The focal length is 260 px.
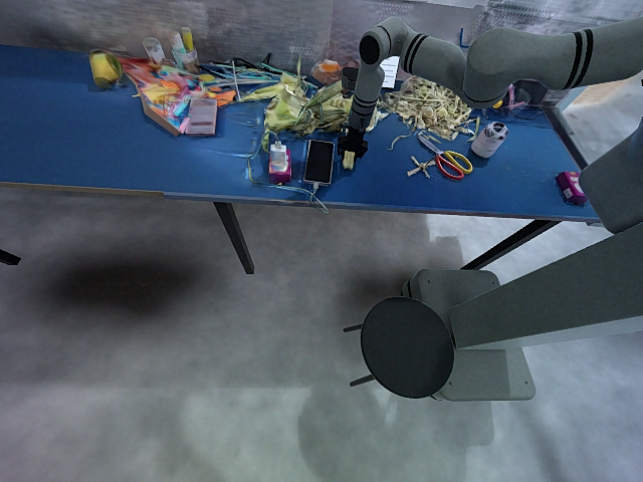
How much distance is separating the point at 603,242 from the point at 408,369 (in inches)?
23.08

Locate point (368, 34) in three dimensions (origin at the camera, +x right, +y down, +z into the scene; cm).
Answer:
(8.4, -37.2, 46.5)

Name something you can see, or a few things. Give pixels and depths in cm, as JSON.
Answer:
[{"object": "black phone", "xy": [322, 168], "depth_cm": 76.2}]

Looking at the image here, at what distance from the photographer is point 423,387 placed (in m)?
0.81

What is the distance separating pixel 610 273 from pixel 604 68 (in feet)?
1.33

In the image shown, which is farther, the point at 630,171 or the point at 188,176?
the point at 188,176

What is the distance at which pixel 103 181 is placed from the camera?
2.248ft

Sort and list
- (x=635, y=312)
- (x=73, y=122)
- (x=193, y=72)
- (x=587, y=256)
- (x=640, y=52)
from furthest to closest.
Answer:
(x=193, y=72) > (x=73, y=122) > (x=587, y=256) > (x=635, y=312) > (x=640, y=52)

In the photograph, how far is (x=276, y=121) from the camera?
0.82 metres

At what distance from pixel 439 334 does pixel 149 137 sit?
1.12 metres

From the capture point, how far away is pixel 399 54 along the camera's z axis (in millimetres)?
490

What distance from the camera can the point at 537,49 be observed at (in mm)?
347

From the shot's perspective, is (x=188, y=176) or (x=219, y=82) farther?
(x=219, y=82)

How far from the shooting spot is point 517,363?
40.51 inches

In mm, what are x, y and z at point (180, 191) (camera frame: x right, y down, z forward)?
(-378, -133, 692)

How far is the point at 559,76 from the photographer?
1.179ft

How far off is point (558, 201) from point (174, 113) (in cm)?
123.5

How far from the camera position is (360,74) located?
0.54 metres
